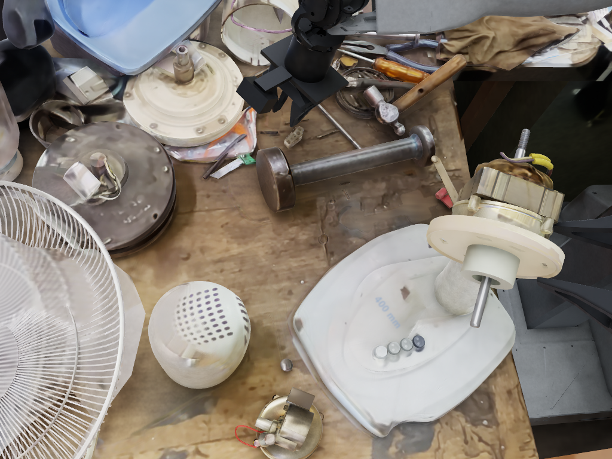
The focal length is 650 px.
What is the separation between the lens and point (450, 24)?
71.4cm

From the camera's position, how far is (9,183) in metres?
0.75

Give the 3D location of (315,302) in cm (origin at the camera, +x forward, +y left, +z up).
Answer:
(82.1, -1.3, -9.2)

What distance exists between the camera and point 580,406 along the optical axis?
4.523ft

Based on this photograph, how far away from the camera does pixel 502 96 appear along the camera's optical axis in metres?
1.43

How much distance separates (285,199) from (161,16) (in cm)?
30.1

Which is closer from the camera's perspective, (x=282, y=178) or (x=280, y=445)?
(x=280, y=445)

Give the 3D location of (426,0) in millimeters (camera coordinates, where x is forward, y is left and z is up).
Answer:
(698, -130, 248)

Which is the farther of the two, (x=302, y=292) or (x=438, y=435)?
(x=302, y=292)

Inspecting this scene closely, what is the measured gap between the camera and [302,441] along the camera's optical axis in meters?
0.71

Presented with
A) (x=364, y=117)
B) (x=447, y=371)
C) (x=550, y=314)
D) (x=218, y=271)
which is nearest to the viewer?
(x=447, y=371)

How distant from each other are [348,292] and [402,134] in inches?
10.92

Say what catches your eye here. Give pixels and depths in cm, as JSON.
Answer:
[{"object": "white vented motor cover", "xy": [214, 340], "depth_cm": 67.4}, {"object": "white wire fan guard", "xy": [9, 351], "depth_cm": 73.5}, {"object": "wooden handled hammer", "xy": [392, 113], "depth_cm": 94.9}, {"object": "dark metal bar", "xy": [278, 199], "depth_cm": 83.8}]

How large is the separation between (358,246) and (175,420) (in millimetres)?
331

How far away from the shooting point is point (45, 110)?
87.1cm

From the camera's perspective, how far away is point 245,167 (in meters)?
0.92

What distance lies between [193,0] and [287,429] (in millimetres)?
577

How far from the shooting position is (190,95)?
2.902 feet
